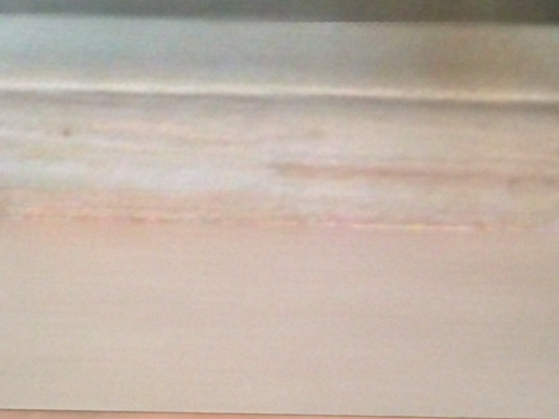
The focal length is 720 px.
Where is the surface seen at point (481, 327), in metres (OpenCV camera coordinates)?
(0.061, 0.036, 0.216)

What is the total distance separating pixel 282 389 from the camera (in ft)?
0.67

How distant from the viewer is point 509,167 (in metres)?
0.26

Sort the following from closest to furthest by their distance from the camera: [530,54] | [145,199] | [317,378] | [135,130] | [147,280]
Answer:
[317,378] → [147,280] → [145,199] → [135,130] → [530,54]

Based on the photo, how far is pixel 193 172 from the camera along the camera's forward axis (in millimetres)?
255

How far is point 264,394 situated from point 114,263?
66 millimetres

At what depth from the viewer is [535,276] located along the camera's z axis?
22.7 centimetres

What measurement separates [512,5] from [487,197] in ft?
0.38

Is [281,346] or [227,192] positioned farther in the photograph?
[227,192]

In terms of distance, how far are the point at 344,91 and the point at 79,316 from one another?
0.438 feet

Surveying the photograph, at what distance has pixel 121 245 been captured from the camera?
0.770 feet

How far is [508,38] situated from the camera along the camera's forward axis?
30.4 centimetres

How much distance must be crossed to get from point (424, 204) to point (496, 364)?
62 millimetres

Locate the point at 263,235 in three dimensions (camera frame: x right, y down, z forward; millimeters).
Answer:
(-5, 9, 237)

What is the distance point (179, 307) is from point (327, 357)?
4.8 cm

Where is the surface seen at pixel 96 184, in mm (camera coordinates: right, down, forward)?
(-64, -9, 251)

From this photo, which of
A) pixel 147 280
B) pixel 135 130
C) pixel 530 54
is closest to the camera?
pixel 147 280

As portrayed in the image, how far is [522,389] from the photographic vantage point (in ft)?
0.67

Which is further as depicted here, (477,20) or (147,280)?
(477,20)

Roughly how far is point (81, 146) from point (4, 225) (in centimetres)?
4.1

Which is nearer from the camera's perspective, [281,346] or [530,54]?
[281,346]

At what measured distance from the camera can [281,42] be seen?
0.30 meters

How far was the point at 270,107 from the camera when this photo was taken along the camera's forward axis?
0.907ft
